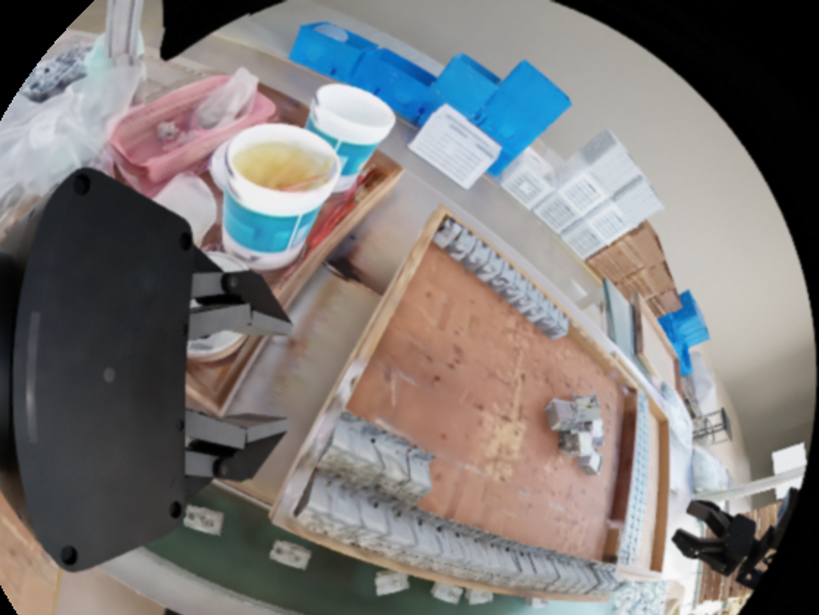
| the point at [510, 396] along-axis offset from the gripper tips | 25.7 cm. |
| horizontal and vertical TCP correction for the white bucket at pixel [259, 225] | Left by 9.3 cm; up by 14.8 cm. |
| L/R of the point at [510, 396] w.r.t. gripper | Right. |
